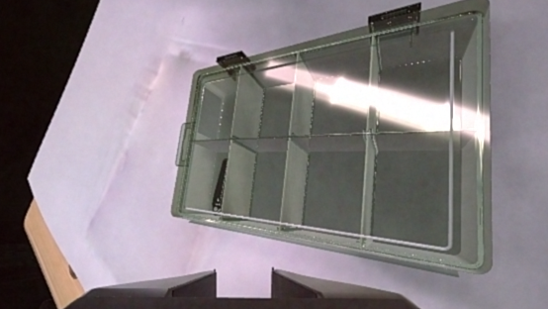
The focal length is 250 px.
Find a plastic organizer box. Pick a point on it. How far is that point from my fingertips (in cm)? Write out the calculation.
Where the fingertips would meet: pixel (243, 284), depth: about 12.1 cm
Plastic organizer box: pixel (416, 164), depth: about 12.5 cm
Forward = object depth - fingertip depth = 12.5 - 12.1 = 0.4 cm
Right of the fingertips: about 8.8 cm
Down from the fingertips: about -5.8 cm
Straight-line distance = sqrt(forward^2 + right^2 + down^2) = sqrt(0.4^2 + 8.8^2 + (-5.8)^2) = 10.5 cm
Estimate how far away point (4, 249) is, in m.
1.11
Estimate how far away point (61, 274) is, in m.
0.42
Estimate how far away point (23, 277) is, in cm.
126.7
